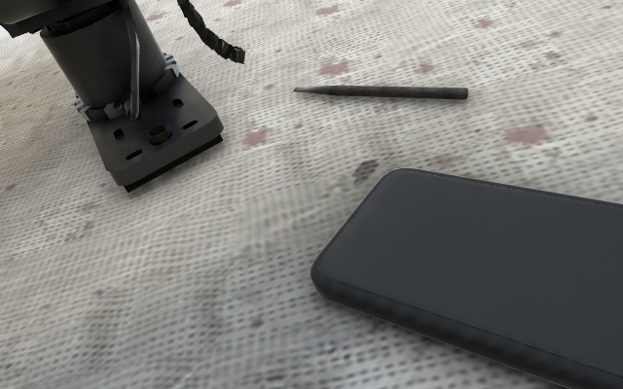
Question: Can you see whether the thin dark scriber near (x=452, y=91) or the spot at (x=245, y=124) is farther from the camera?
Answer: the spot at (x=245, y=124)

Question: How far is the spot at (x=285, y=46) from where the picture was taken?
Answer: about 43.2 cm

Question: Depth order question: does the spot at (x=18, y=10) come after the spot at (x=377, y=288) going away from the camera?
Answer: yes

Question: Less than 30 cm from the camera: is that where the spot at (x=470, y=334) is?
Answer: yes

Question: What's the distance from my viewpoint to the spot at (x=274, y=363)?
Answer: about 21.5 cm

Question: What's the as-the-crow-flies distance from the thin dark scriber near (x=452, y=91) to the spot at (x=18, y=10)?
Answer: about 23.9 cm

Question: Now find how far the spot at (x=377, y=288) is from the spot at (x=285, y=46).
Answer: about 26.5 cm

